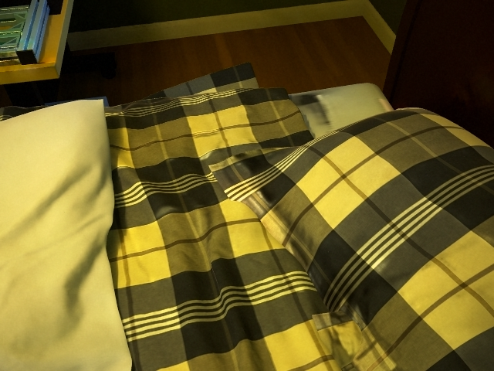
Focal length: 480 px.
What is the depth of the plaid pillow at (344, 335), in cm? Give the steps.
Actual size ≈ 6.0 cm
Edge pixels: (327, 347), (358, 326)
Size in the image = √((358 − 327)² + (347 − 326)²) = 37 px
Depth = focal length × actual size / size in the image = 480 × 6.0 / 37 = 77.8 cm
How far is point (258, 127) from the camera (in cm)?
116.9
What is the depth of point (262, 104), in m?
1.221
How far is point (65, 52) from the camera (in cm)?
221.6
